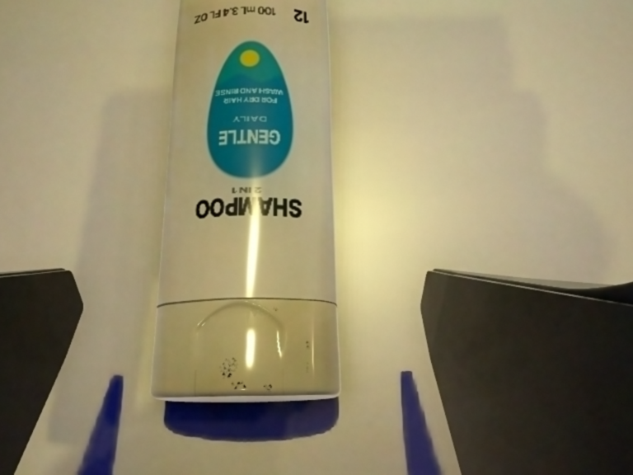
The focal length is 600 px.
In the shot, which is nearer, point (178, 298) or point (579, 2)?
point (178, 298)

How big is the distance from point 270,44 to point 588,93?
0.336 ft

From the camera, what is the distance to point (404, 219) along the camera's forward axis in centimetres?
17.9

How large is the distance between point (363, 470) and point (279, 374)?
0.042 m

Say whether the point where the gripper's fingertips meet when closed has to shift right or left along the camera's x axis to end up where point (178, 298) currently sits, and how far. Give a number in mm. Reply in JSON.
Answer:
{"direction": "left", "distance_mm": 19}

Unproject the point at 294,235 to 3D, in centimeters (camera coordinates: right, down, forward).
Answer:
(-0.5, -0.1, 14.9)

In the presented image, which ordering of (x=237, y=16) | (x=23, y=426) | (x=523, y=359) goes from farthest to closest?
(x=237, y=16), (x=23, y=426), (x=523, y=359)

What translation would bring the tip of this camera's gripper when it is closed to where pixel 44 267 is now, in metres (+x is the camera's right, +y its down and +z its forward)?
(-0.066, -0.002, 0.047)

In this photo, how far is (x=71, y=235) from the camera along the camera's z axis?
0.179 m

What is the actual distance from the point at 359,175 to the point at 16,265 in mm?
106

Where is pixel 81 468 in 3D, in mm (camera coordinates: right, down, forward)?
(-63, 62, 159)

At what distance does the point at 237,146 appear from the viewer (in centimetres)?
15.5

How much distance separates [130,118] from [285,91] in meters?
0.059

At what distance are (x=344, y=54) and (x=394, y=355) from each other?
98mm

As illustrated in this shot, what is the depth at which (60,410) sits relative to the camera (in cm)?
16.3

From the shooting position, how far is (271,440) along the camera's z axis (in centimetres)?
16.0

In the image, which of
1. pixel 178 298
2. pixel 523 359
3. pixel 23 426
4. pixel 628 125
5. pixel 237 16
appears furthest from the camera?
pixel 628 125

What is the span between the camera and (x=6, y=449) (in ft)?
0.327

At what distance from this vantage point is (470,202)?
0.181m

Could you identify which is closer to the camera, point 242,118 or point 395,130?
point 242,118

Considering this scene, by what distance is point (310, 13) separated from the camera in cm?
17.2

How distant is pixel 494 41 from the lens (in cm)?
19.8

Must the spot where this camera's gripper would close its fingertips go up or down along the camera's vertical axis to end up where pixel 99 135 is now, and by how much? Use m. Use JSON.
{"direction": "up", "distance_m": 0.043}

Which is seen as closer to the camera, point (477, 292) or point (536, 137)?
point (477, 292)

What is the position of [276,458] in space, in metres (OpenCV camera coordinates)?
(-0.011, 0.059, 0.159)

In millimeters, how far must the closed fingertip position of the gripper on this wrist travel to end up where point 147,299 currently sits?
56

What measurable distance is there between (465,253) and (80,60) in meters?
0.139
